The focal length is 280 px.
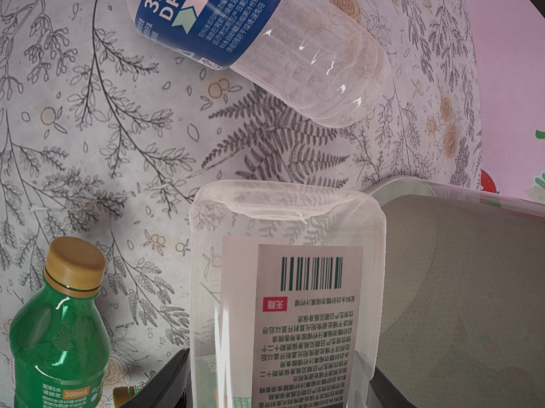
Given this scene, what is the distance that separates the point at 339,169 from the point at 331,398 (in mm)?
169

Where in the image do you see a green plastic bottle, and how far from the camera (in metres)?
(54, 339), 0.090 metres

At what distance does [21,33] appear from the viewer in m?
0.085

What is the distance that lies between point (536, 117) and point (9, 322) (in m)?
0.609

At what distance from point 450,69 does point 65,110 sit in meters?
0.356

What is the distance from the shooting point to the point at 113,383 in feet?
0.539

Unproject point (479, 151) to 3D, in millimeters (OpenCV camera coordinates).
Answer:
(309, -78, 336)

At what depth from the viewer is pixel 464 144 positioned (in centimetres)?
30.4

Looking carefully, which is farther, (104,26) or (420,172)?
(420,172)

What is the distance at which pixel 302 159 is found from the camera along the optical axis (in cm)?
18.9

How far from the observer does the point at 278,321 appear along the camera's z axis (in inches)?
2.37

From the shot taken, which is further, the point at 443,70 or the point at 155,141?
the point at 443,70

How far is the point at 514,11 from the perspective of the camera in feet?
0.703

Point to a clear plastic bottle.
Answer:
(264, 244)

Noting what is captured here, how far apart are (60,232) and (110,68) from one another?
9.4 centimetres

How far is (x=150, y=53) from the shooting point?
0.125 metres

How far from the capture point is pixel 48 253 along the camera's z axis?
96 millimetres

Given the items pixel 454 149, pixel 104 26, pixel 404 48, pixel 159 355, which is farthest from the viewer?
pixel 454 149

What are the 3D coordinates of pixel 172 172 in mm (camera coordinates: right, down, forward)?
(-56, -18, 151)
